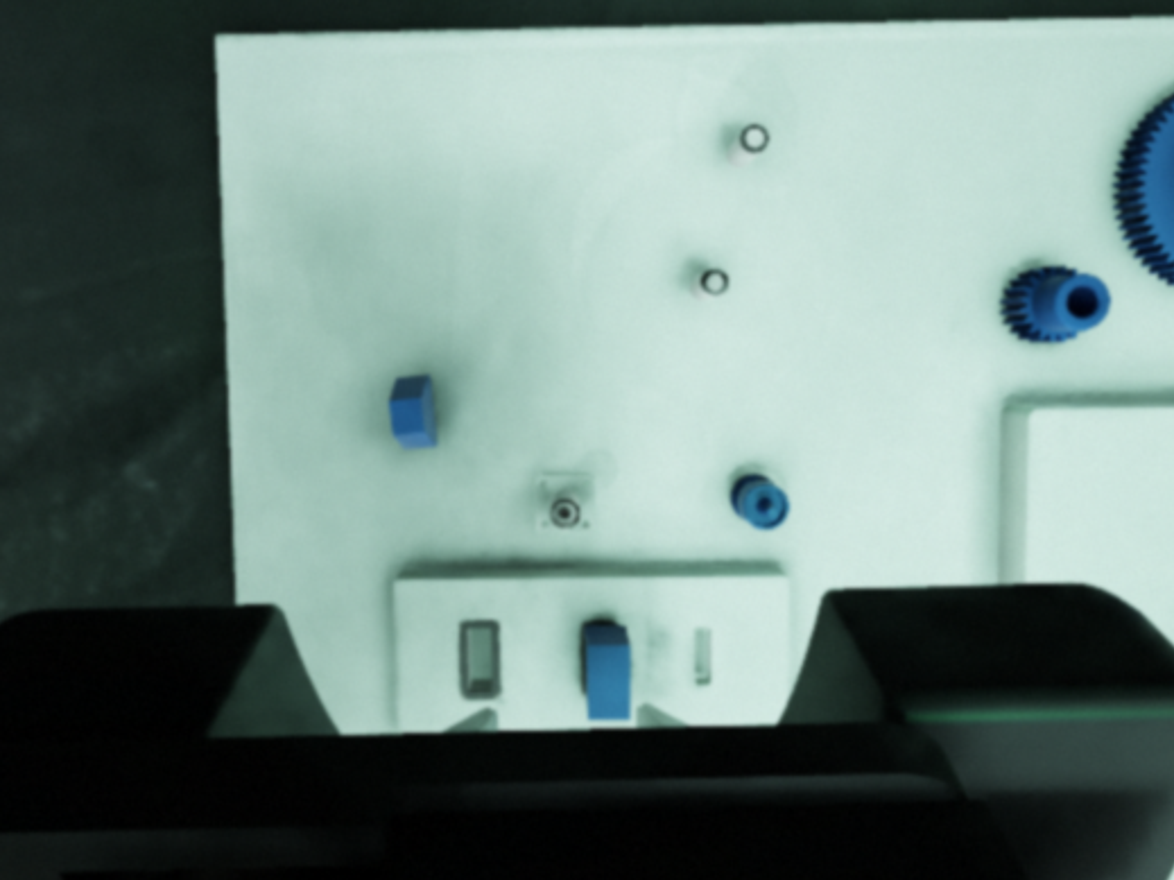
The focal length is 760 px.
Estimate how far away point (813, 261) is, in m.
0.23
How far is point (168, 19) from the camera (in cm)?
23.0
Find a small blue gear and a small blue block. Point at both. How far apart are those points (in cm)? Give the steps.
Small blue gear: at (1073, 306), depth ≈ 21.5 cm
Small blue block: at (410, 401), depth ≈ 20.3 cm
Difference across the image ≈ 18.7 cm
Depth difference = 21.5 − 20.3 = 1.2 cm
Straight-line distance = √(difference across the image² + depth difference²) = √(18.7² + 1.2²) = 18.7 cm
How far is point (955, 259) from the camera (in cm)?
22.4
